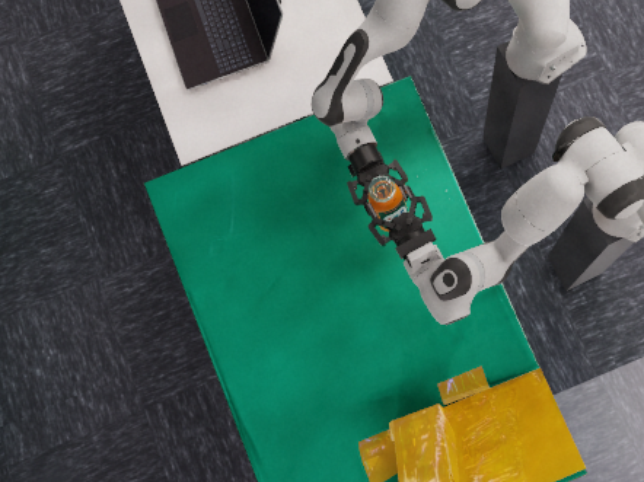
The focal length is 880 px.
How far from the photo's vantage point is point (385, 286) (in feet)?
7.732

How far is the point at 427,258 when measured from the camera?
1.945 meters

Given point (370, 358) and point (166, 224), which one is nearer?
point (370, 358)

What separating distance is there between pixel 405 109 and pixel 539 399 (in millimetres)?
874

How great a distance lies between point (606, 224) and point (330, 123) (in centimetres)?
78.4

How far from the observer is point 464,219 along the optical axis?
2368 millimetres

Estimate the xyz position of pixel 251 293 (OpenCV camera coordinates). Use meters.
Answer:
(-0.189, 0.142, 2.399)

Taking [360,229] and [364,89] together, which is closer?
[364,89]

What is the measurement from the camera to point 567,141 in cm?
169.2

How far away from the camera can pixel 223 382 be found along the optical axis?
7.732 ft

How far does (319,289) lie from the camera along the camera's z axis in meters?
2.378

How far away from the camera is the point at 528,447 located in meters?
2.209

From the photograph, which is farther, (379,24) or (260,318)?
(260,318)

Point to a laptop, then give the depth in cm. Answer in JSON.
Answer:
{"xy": [211, 0], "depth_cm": 258.2}

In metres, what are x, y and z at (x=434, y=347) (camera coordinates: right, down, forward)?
(0.298, 0.281, 2.305)

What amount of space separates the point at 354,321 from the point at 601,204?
2.838ft

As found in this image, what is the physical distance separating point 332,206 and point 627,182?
95.8 cm

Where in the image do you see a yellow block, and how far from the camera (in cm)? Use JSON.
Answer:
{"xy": [516, 443], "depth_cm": 221.5}

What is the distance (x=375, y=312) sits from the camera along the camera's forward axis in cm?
234.5
